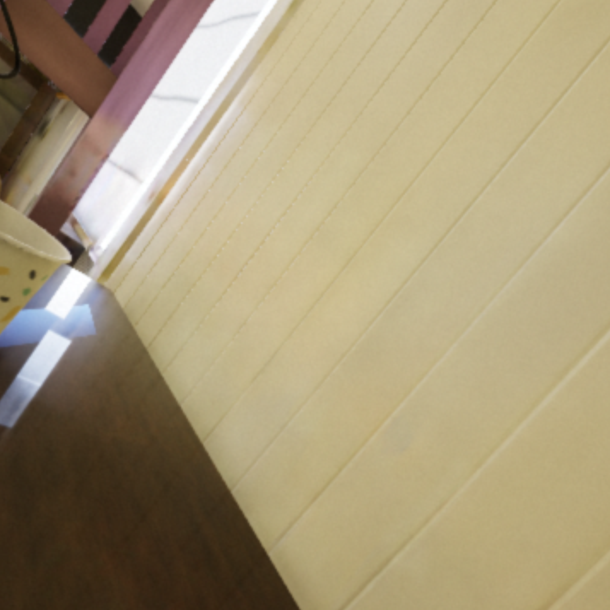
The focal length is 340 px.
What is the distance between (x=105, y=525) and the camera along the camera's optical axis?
179 mm

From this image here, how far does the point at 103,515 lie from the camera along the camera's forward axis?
186 mm

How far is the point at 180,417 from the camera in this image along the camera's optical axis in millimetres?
389

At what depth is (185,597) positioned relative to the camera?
0.550ft

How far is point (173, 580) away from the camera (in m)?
0.17

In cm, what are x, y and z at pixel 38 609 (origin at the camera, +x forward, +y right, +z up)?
(11.6, -12.6, -14.2)

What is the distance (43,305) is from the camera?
416 millimetres

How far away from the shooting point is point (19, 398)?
0.23 m

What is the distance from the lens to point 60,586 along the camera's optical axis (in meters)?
0.13

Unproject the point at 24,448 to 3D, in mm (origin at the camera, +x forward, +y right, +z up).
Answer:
(195, -192, -101)

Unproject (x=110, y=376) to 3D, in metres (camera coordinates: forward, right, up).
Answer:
(0.364, -0.232, -0.095)

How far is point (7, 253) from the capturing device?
20.5cm

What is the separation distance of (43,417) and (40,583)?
0.452ft
